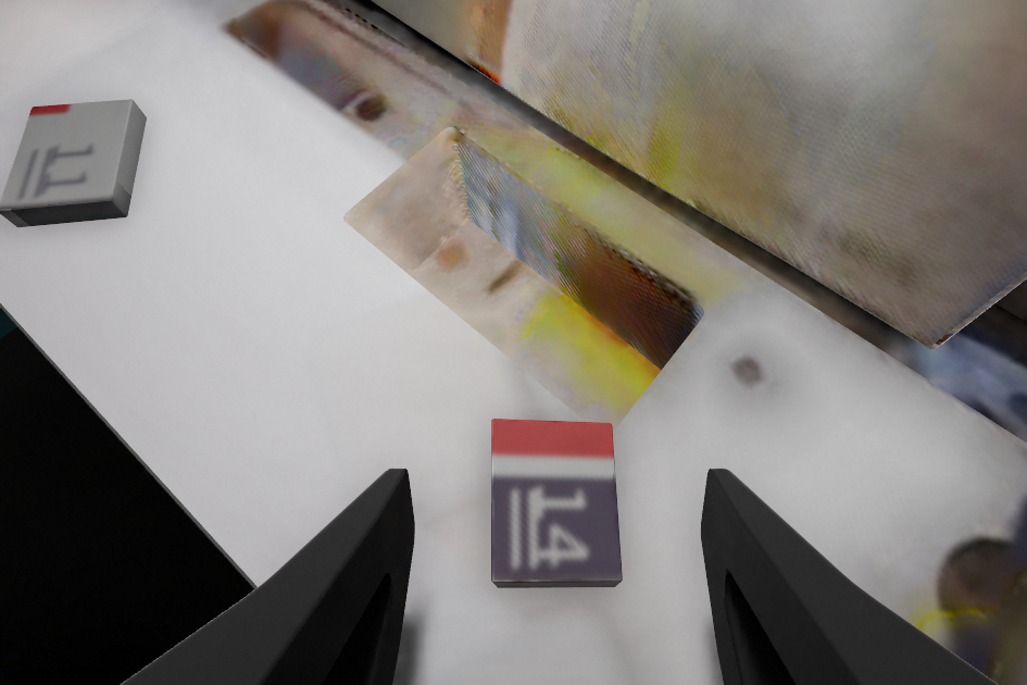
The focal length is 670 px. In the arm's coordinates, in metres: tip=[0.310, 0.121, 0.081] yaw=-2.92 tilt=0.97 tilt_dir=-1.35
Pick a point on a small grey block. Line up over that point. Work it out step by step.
Small grey block: pixel (74, 144)
Going straight down, the gripper lands at: (557, 514)
Offset right in the picture ≈ -0.121 m
Offset up in the picture ≈ 0.088 m
Picture right, in the arm's axes = (cos(yaw), sin(yaw)) = (cos(-2.92), sin(-2.92)) = (-0.976, -0.220)
Picture up, in the arm's axes = (-sin(yaw), cos(yaw)) = (0.220, -0.976)
Move = offset right * picture right + offset up * picture up = -0.121 * (-0.976, -0.220) + 0.088 * (0.220, -0.976) = (0.137, -0.059) m
Goal = tip + move = (0.310, 0.121) + (0.137, -0.059) = (0.447, 0.062) m
Distance to move = sqrt(0.137^2 + (-0.059)^2) = 0.149 m
Already lined up (within 0.02 m)? 0.149 >= 0.02, so no
